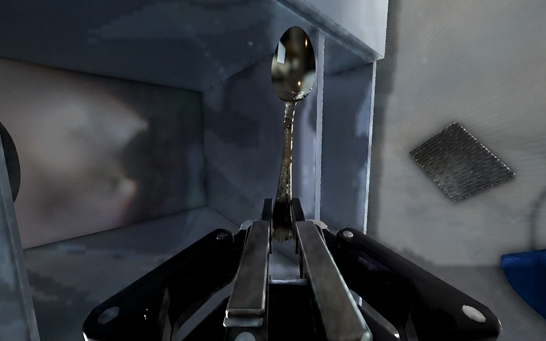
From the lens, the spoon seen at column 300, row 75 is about 13.9 cm away.
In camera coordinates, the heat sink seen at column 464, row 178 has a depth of 23.4 cm.
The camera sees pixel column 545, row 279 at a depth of 18.8 cm.
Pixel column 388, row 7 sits 27.6 cm from the camera.
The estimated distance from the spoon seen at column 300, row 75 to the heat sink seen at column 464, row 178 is 25.1 cm.
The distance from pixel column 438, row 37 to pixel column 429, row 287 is 31.5 cm.
